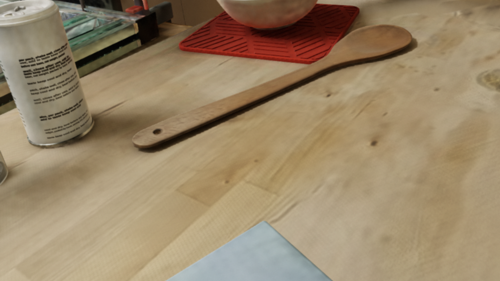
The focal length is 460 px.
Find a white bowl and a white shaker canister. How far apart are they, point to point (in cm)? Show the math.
White bowl: pixel (281, 5), depth ≈ 50.9 cm
White shaker canister: pixel (64, 115), depth ≈ 37.2 cm
Difference across the image ≈ 20.3 cm
Depth difference = 50.9 − 37.2 = 13.7 cm
Distance = √(difference across the image² + depth difference²) = √(20.3² + 13.7²) = 24.5 cm
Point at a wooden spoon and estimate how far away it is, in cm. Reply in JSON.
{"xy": [388, 36], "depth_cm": 53.4}
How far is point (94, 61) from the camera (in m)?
0.630
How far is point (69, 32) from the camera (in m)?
0.675
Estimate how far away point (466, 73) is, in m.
0.454
